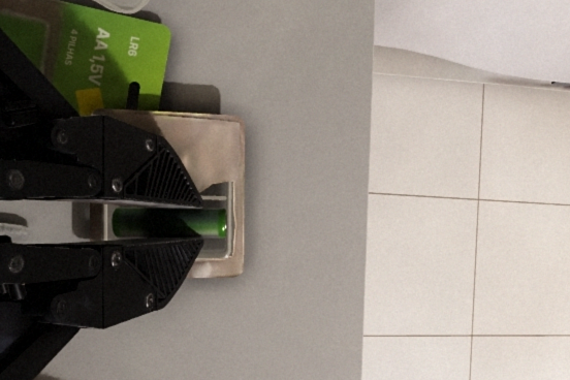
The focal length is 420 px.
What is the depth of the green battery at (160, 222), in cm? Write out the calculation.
Real size ≈ 5.0 cm
Opposite edges: (111, 222), (226, 222)
Apparent size = 226 − 111 = 115 px
Depth = focal length × real size / apparent size = 420 × 5.0 / 115 = 18.3 cm
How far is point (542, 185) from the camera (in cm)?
139.3
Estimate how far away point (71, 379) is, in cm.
19.6
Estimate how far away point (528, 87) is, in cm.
137.3
